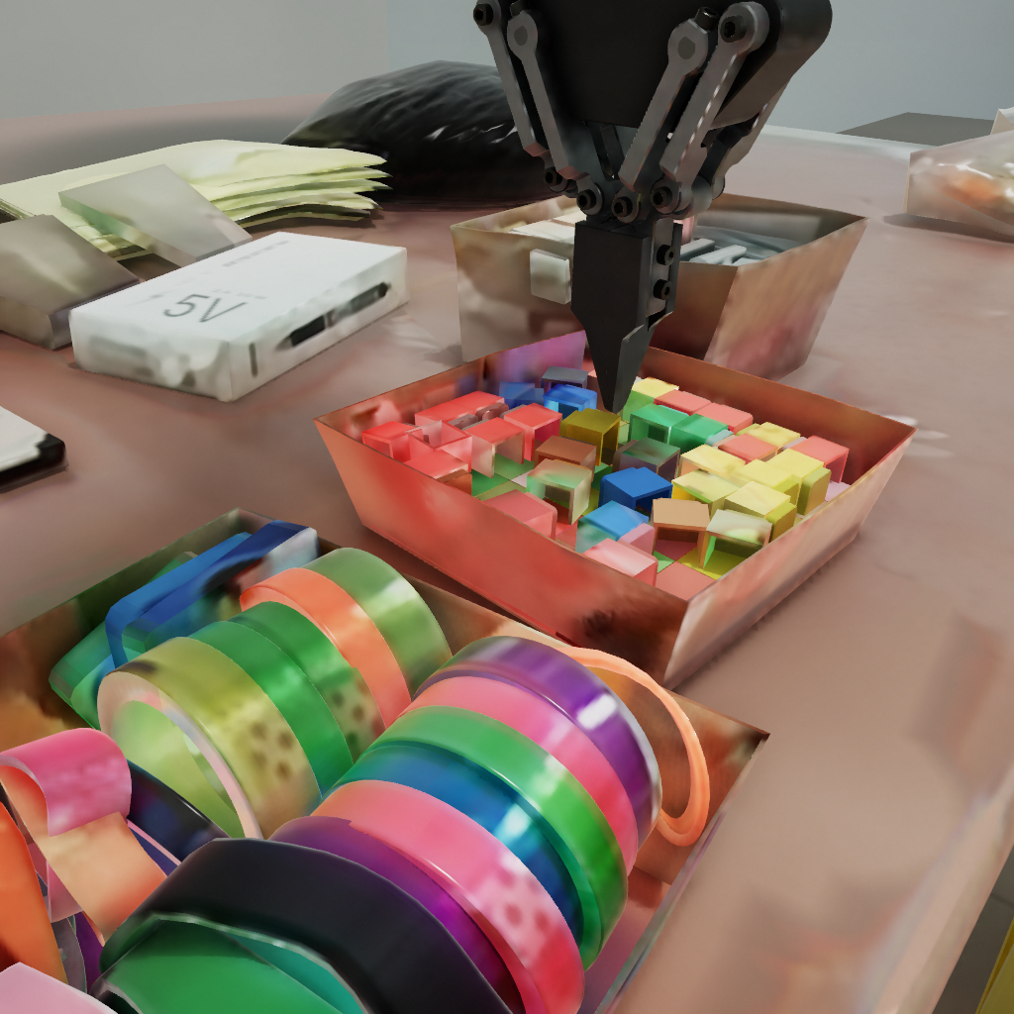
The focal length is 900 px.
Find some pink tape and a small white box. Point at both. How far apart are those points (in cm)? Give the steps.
Pink tape: at (499, 911), depth ≈ 12.0 cm
Small white box: at (264, 329), depth ≈ 38.4 cm
Difference in the image plane ≈ 16.5 cm
Depth difference = 38.4 - 12.0 = 26.4 cm
Straight-line distance = √(difference in the image plane² + depth difference²) = √(16.5² + 26.4²) = 31.1 cm
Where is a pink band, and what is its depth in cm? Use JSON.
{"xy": [96, 788], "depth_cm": 13.0}
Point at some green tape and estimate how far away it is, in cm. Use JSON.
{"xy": [601, 868], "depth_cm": 13.8}
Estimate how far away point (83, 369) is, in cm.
40.2
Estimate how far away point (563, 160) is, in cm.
24.6
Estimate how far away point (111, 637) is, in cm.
18.6
